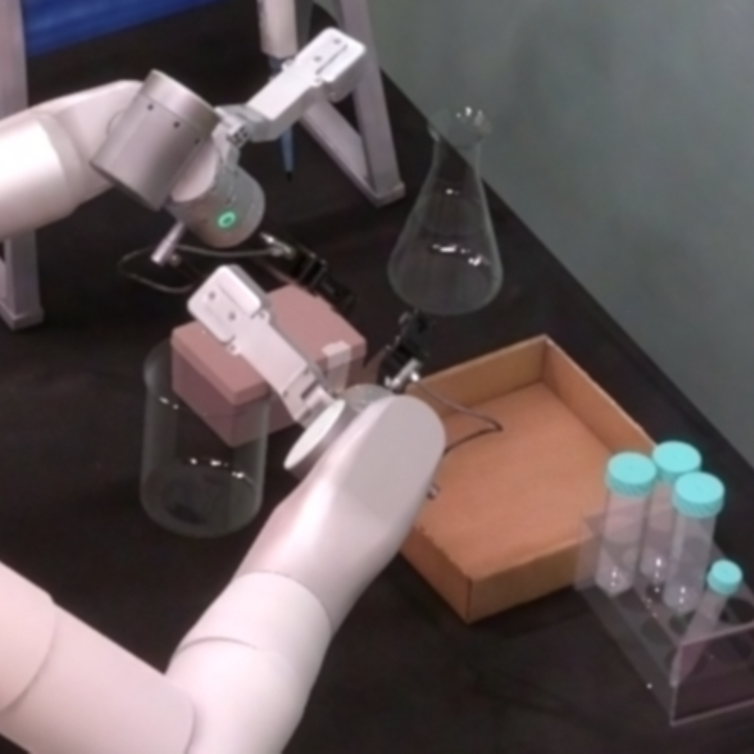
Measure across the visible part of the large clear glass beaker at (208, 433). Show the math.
Actual size ~ 8.7 cm
Opposite edges: (143, 431), (266, 435)
Size in pixels = sqrt((266 - 143)**2 + (435 - 431)**2) = 123 px
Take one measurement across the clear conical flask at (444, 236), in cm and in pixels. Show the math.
Actual size ~ 15.5 cm
Opposite edges: (444, 108), (444, 314)
Size in pixels = 314 - 108 = 206 px
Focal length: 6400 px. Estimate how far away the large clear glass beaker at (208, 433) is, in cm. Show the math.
Depth = focal length * actual size / size in pixels = 6400 * 8.7 / 123 = 452.7 cm
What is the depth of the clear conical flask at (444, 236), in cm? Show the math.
Depth = focal length * actual size / size in pixels = 6400 * 15.5 / 206 = 481.6 cm
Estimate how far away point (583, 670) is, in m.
4.446
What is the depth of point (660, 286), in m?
5.269
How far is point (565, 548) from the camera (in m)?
4.486
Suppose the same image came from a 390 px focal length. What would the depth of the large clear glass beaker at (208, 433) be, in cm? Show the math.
Depth = focal length * actual size / size in pixels = 390 * 8.7 / 123 = 27.6 cm
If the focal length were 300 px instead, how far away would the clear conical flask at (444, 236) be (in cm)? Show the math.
Depth = focal length * actual size / size in pixels = 300 * 15.5 / 206 = 22.6 cm
